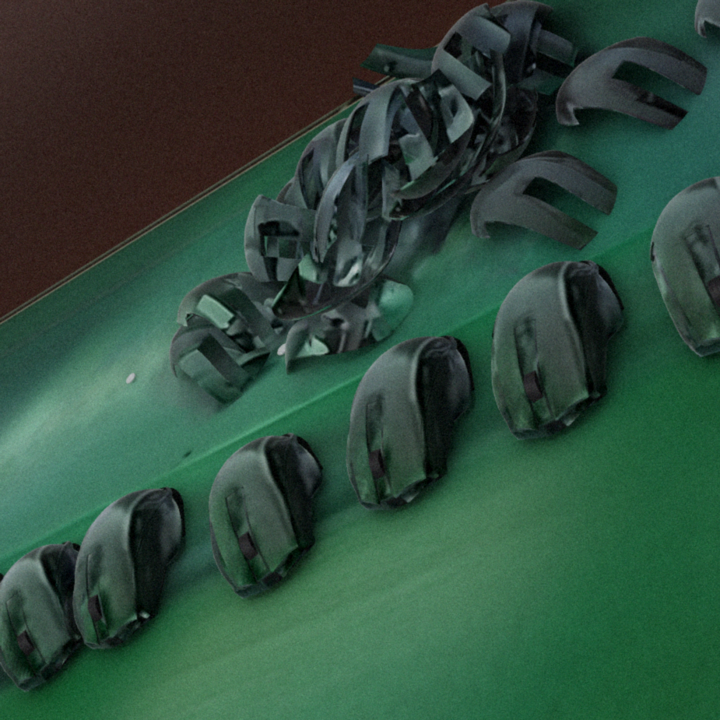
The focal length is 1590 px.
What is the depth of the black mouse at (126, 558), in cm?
101.4
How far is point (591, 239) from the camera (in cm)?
89.4
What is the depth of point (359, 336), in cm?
97.4
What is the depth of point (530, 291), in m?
0.837
